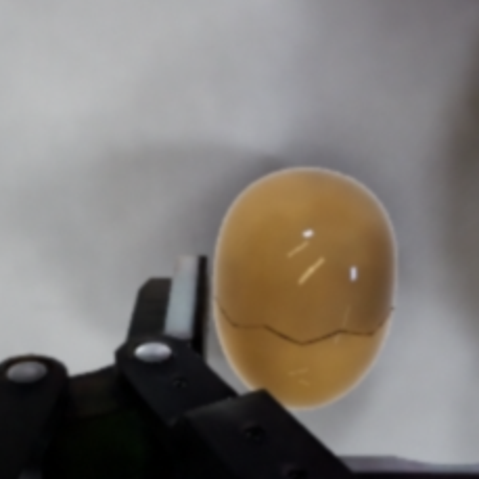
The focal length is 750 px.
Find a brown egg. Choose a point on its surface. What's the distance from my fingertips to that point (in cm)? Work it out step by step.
Where the fingertips would meet: pixel (355, 284), depth ≈ 16.8 cm
Brown egg: pixel (310, 243), depth ≈ 16.1 cm
Forward = object depth − fingertip depth = 16.1 − 16.8 = -0.7 cm
Right of the fingertips ≈ -1.1 cm
Down from the fingertips ≈ -0.9 cm
Straight-line distance = √(forward² + right² + down²) = √((-0.7)² + (-1.1)² + (-0.9)²) = 1.6 cm
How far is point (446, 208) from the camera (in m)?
0.203
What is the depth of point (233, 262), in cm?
17.0
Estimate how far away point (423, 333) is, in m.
0.220
